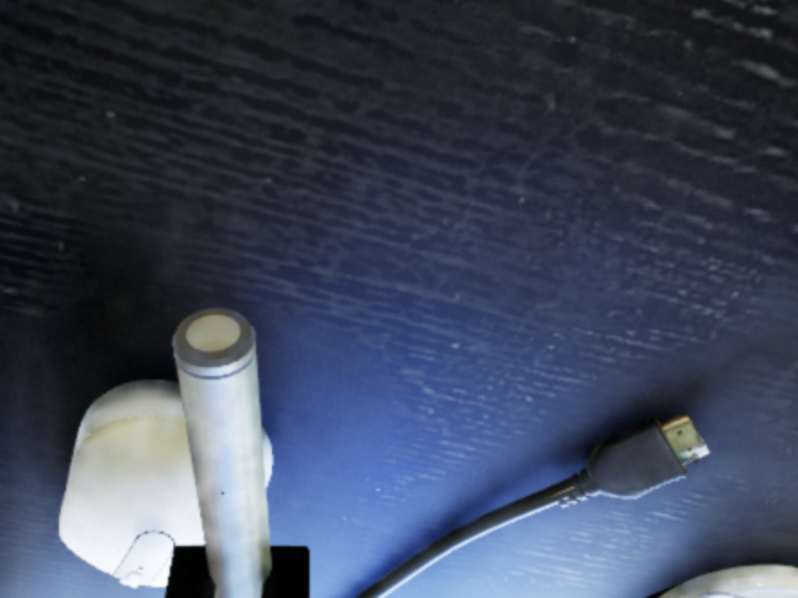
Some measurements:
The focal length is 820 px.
Is the hdmi cable at (x=664, y=457) within a radius of 72 millimeters around the gripper fingertips?
a) Yes
b) No
b
